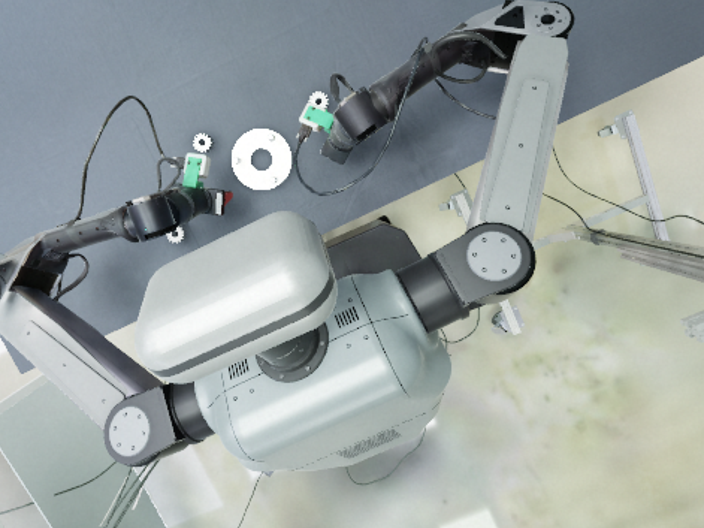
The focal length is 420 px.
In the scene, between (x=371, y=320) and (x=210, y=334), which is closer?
(x=210, y=334)

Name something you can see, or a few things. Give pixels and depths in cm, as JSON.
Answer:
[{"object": "metal carrier plate", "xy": [280, 160], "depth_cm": 92.9}]

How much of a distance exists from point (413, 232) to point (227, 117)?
113.9cm

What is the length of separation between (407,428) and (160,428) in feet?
1.175

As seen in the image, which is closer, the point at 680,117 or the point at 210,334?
the point at 210,334

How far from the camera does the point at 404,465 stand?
2108 millimetres

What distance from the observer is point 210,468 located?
2066mm

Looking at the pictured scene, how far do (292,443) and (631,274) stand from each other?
1.976 meters

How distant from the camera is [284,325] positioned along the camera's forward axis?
334 mm

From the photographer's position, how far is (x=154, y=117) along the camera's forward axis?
2.960ft

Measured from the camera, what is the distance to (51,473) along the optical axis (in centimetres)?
124.1

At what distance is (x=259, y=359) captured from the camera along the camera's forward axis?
494 mm

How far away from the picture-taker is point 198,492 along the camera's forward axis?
6.849 feet

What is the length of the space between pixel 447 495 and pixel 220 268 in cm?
218.9

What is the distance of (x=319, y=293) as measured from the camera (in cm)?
33.3

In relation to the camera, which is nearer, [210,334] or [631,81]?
[210,334]

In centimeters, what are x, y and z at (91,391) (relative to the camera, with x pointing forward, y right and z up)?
(55.5, -35.9, -17.5)

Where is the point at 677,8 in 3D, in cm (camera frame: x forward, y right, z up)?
(92.2, 67.7, 53.7)
